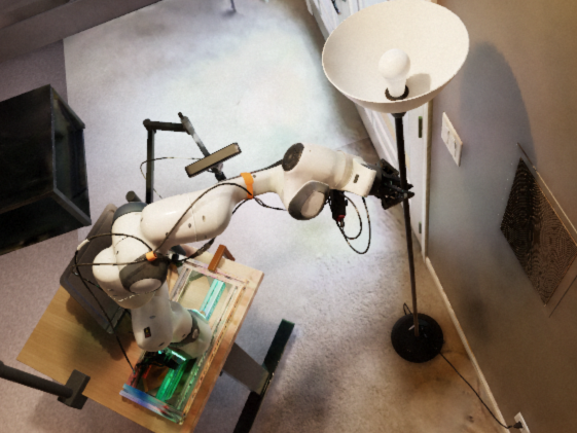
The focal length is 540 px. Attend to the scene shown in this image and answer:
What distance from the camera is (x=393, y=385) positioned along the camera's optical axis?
7.706 ft

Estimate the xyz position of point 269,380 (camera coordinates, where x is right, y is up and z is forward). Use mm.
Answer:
(-81, -711, 2349)

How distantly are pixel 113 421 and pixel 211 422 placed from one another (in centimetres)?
48.4

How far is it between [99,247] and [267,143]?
1467 mm

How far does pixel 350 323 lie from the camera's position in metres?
2.512

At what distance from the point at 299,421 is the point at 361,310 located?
22.28 inches

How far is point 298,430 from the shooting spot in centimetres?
234.0

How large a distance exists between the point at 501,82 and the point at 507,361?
1.069 m

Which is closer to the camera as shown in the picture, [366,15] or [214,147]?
[366,15]

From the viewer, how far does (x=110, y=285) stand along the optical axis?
123.9 cm

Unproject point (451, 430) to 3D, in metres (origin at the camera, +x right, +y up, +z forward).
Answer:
(0.660, -0.870, 2.224)

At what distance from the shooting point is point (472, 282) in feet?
6.066

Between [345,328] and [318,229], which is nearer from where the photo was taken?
[345,328]

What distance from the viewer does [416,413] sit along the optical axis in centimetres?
227.8

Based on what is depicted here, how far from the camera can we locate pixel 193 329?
5.425ft

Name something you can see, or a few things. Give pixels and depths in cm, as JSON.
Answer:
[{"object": "floor lamp", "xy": [366, 53], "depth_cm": 103.7}]

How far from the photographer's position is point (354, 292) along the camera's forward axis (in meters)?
2.577

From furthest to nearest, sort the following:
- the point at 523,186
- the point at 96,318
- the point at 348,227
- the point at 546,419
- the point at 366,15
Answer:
the point at 348,227, the point at 96,318, the point at 546,419, the point at 523,186, the point at 366,15
